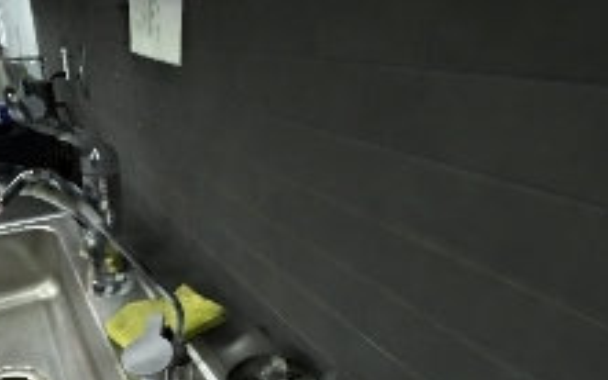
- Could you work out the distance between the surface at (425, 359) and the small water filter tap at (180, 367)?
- Approximately 7.4 inches.
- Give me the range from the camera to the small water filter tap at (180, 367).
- Approximately 12.9 inches.
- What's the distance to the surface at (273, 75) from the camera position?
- Approximately 14.7 inches.
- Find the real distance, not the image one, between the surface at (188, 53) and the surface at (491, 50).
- Approximately 13.1 inches.
